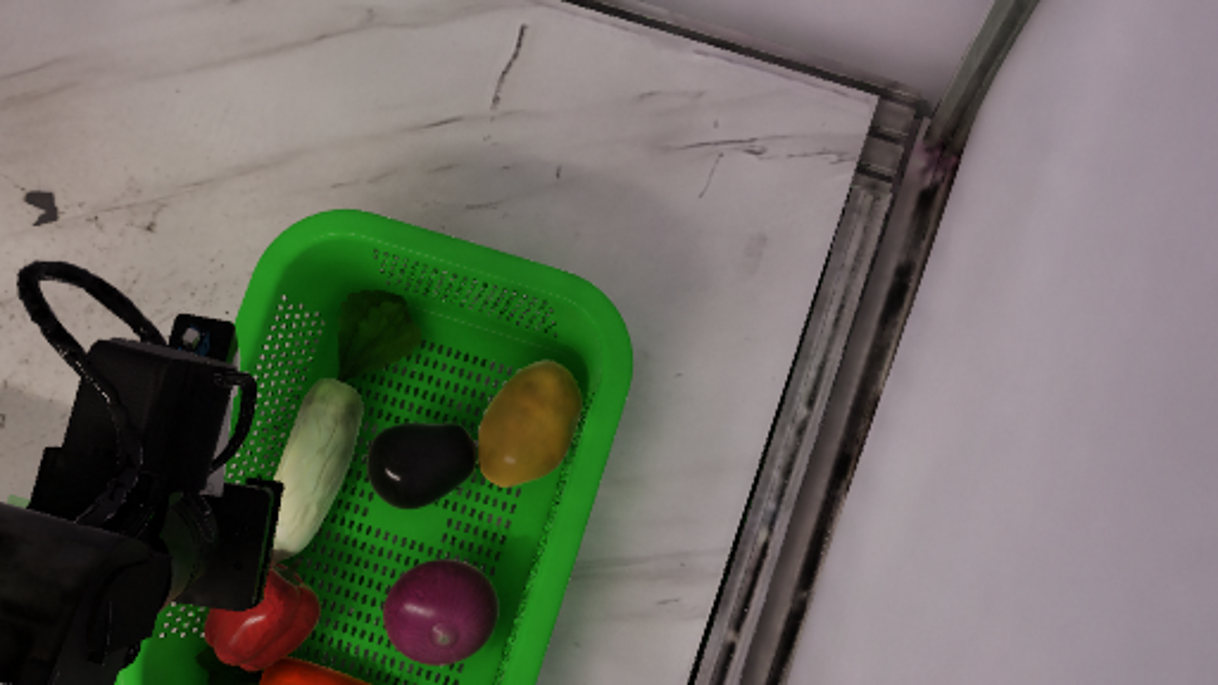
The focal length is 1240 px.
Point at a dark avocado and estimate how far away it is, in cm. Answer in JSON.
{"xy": [436, 472], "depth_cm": 84.1}
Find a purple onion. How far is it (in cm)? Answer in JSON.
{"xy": [453, 591], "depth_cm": 81.6}
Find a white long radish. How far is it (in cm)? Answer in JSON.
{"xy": [310, 457], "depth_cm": 84.8}
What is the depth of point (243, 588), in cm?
64.7
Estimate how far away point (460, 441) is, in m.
0.850
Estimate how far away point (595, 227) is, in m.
0.915
